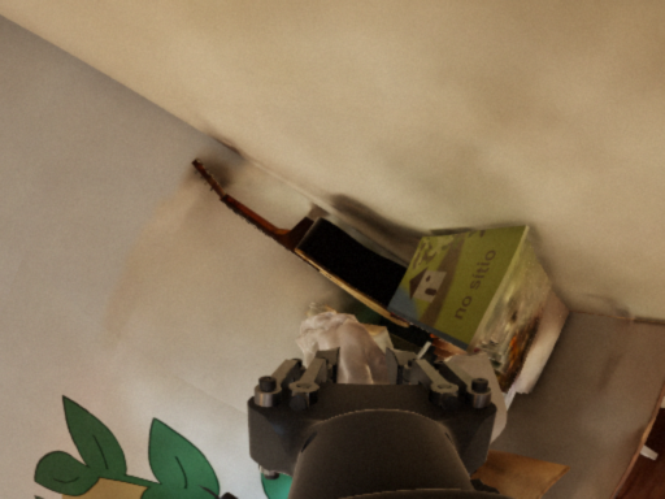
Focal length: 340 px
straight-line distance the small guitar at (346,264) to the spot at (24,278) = 74.4 centimetres
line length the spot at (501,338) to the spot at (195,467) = 72.8 centimetres
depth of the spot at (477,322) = 29.2 centimetres
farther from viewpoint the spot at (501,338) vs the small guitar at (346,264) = The small guitar at (346,264)
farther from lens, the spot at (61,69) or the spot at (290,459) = The spot at (61,69)
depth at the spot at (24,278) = 56.4 centimetres
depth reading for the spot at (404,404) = 11.5 centimetres
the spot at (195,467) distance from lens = 64.5 centimetres
